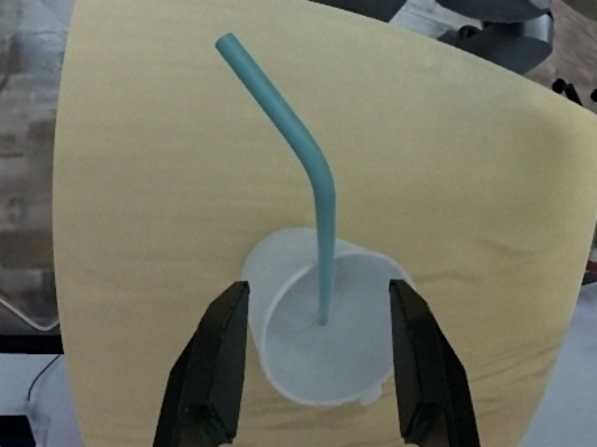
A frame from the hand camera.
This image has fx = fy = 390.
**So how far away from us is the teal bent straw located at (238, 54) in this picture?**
0.116 m

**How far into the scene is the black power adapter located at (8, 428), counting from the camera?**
0.484 m

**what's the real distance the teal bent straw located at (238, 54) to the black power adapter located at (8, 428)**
0.727 m

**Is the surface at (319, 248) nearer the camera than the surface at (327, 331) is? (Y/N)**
Y

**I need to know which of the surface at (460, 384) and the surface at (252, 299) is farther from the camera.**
the surface at (252, 299)

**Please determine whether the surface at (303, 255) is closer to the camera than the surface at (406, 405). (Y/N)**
N

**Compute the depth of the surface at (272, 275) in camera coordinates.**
0.210 m

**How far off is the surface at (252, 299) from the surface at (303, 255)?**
0.042 m

